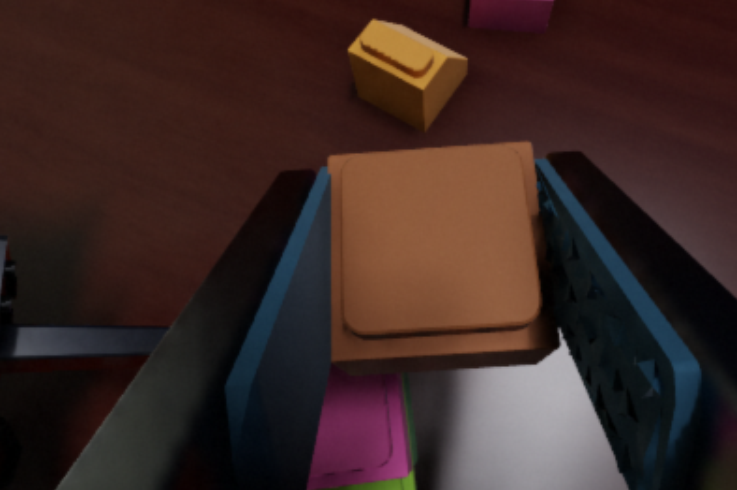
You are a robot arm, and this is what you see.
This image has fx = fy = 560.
Work out where to send the fingers, relative to themselves, to reach the yellow sloped brick at pixel 386,60.

left by 0.4 in, up by 0.4 in, forward by 4.5 in

Work out where to send the fingers, relative to themselves, to reach the pink brick at pixel 520,4.

right by 1.6 in, up by 1.0 in, forward by 5.8 in

